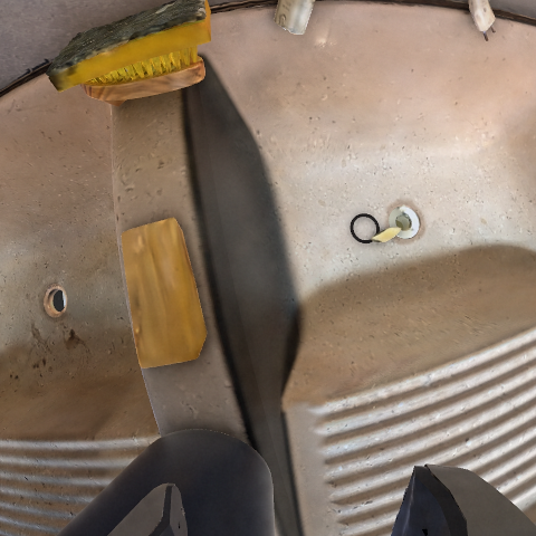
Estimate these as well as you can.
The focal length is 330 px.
what sideways move puts the gripper in line with the yellow-brown rectangular block seen at (173, 288)? A rough figure will do.
3 in left

How far are the gripper fingertips from the spot at pixel (366, 74)? A rough figure will do.
16 in

Checking alignment with the spot at pixel (495, 429): does the arm go left or right?
right

Does the TCP fall short of the yellow-brown rectangular block seen at (173, 288) after 10 in along its heading?
no

The spot at pixel (495, 429): still ahead of the fingertips after they advance 5 in in the direction they face?
yes

